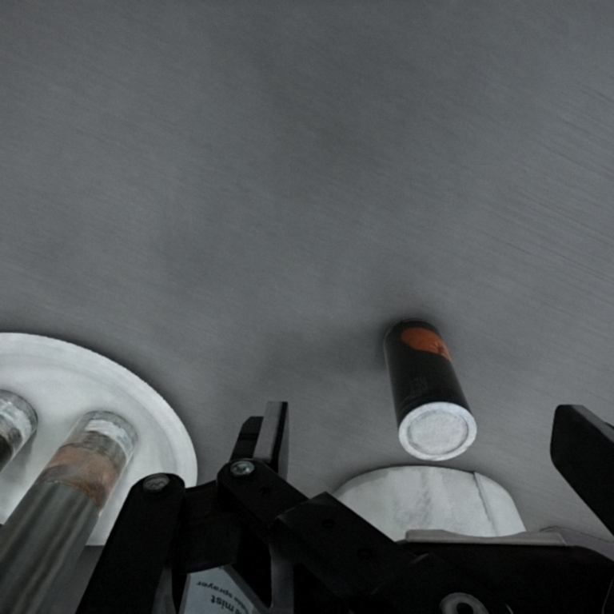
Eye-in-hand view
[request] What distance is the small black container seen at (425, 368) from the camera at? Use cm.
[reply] The z-distance from the camera to the small black container seen at (425, 368) is 26.2cm.
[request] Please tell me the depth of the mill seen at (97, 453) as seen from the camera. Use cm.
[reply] The mill seen at (97, 453) lies at roughly 33.2cm from the camera.
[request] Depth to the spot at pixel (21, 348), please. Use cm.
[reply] The z-distance from the camera to the spot at pixel (21, 348) is 31.9cm.
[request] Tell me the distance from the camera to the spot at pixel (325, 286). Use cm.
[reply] The spot at pixel (325, 286) appears at a camera distance of 30.8cm.
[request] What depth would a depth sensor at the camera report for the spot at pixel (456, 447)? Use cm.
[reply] The z-distance from the camera to the spot at pixel (456, 447) is 24.9cm.
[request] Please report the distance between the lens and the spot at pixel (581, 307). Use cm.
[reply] The depth of the spot at pixel (581, 307) is 30.5cm.
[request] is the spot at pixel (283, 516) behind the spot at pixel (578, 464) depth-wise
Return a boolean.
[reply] false
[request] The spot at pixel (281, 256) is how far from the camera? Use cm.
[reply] The depth at the spot at pixel (281, 256) is 30.0cm.
